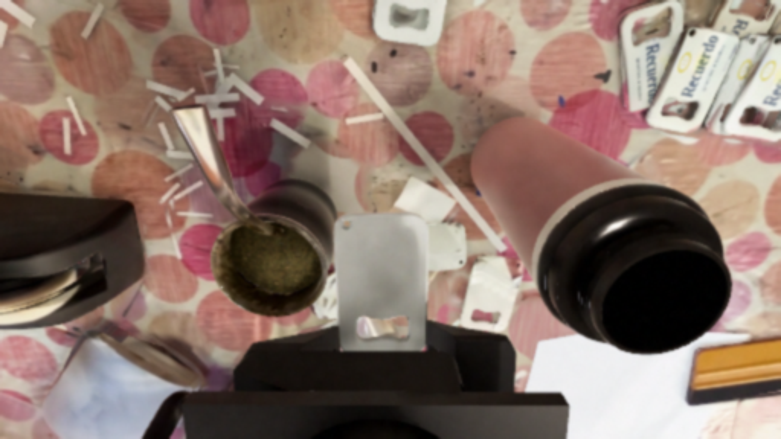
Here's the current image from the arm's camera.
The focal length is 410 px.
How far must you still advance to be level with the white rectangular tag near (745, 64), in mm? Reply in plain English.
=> Something like 127 mm.
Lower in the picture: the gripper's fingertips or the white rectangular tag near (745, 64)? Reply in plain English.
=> In the picture, the gripper's fingertips appear lower than the white rectangular tag near (745, 64).
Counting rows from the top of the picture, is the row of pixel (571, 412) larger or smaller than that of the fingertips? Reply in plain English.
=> The row number is larger for pixel (571, 412).
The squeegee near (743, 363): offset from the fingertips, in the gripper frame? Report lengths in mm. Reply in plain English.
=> Shift 372 mm to the right, 131 mm down and 190 mm forward.
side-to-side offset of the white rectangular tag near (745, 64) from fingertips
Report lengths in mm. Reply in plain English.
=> From here, 271 mm to the right.
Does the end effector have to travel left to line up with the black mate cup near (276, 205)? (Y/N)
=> Y
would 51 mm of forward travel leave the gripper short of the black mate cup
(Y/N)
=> Y
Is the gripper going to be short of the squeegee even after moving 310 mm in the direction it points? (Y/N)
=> N
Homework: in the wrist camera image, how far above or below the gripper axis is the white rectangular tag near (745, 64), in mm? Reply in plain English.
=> 155 mm up in the wrist view.
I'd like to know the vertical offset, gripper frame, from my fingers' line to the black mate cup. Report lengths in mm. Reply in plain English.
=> Move 55 mm up.
